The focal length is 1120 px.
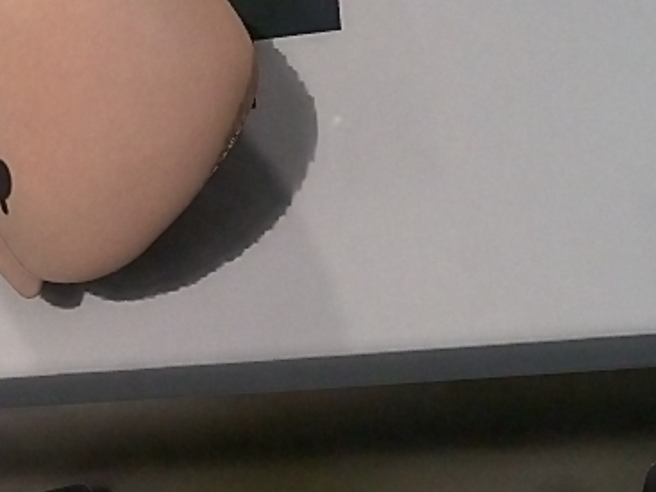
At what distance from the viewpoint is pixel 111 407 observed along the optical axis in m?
1.06

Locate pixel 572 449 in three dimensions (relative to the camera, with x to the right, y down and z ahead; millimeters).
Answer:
(219, 184, 1063)

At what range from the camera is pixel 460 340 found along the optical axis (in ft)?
1.00

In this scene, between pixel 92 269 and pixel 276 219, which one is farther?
pixel 276 219

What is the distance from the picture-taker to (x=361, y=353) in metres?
0.30

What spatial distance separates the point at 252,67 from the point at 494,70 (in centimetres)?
9.5

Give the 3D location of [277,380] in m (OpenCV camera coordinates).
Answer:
(-0.014, 0.037, 0.314)

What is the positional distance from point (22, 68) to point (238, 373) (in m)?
0.10

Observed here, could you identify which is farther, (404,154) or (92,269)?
(404,154)

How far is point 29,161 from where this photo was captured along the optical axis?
0.26m

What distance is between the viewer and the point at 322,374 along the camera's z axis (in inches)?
12.35

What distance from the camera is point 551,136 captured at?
334 mm

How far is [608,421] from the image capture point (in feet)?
3.53

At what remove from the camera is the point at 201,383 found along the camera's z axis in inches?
12.28

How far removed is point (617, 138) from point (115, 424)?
79.5cm

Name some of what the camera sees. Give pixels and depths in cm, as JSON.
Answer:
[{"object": "rounded peach-colored toy", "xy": [92, 95], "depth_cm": 24.8}]

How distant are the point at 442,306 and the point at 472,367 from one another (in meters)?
0.02
